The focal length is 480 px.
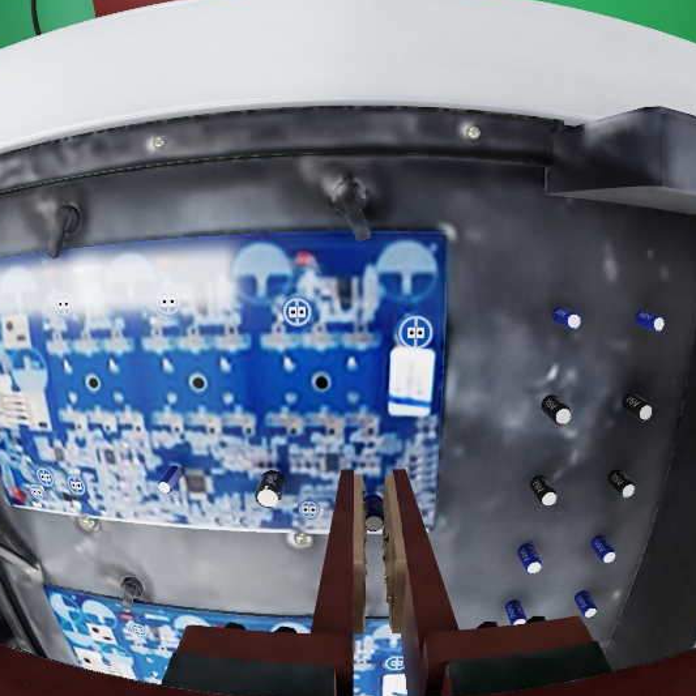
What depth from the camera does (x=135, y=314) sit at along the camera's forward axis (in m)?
0.13

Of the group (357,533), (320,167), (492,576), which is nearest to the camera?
(357,533)

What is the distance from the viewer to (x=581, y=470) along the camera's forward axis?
0.474ft

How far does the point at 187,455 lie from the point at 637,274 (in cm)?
15.3

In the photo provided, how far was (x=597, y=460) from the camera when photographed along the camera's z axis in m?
0.14

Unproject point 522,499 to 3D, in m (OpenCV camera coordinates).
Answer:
(0.059, 0.050, 0.147)

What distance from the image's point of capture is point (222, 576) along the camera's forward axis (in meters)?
0.16

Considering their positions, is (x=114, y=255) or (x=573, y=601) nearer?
(x=114, y=255)

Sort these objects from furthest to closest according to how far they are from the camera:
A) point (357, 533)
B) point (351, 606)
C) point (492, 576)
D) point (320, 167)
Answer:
point (492, 576) → point (320, 167) → point (357, 533) → point (351, 606)

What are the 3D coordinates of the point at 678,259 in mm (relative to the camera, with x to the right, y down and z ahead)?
(106, -30, 127)

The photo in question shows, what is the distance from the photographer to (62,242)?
0.411 ft

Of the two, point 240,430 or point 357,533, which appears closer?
point 357,533

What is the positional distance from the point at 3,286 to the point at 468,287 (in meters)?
0.15

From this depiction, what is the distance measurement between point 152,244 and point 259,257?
0.03 m

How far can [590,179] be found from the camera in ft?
0.33

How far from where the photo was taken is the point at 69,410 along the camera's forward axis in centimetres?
14.1

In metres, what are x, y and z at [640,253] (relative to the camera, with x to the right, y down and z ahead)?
(0.090, -0.030, 0.127)

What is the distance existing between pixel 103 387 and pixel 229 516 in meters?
0.06

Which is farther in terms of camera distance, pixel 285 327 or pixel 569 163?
pixel 285 327

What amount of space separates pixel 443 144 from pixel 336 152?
2.8 cm

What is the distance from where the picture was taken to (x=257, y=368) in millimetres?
136

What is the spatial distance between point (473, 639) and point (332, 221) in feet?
0.35

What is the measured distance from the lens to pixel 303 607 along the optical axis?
0.16 metres
